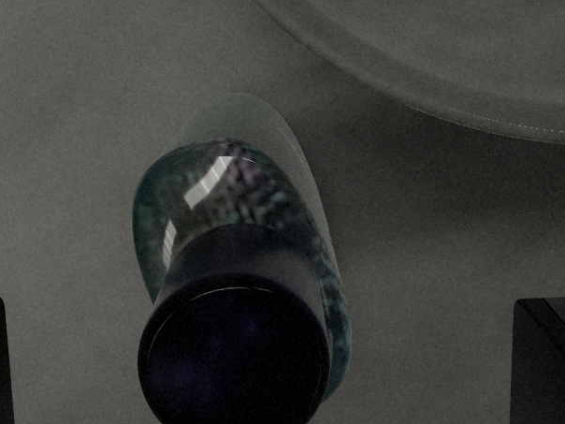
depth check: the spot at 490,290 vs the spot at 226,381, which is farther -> The spot at 490,290.
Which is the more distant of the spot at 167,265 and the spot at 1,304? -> The spot at 167,265.
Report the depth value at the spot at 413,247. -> ~221 mm.
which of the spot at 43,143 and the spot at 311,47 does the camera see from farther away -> The spot at 43,143.
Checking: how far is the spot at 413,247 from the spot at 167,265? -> ~103 mm.
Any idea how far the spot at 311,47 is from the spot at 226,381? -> ~52 mm.
